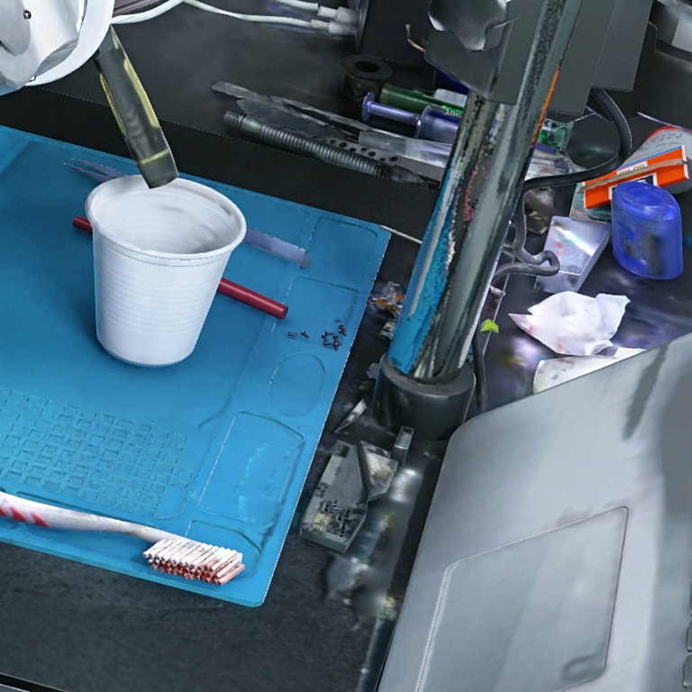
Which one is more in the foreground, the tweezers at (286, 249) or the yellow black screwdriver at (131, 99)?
The yellow black screwdriver
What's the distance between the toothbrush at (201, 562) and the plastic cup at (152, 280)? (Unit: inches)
5.7 inches
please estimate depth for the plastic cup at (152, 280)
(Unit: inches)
37.0 inches
